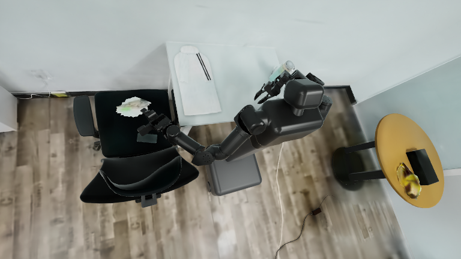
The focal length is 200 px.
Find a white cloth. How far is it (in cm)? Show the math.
Pixel: (195, 63)
Opposite edges: (178, 83), (212, 76)
Apparent size = sqrt((212 - 178)^2 + (83 - 76)^2) = 35 px
Real size: about 24.1 cm
Depth = focal length * real size / apparent size = 200 * 24.1 / 35 = 137.7 cm
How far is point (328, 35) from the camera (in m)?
1.74
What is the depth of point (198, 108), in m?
1.30
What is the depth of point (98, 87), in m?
1.73
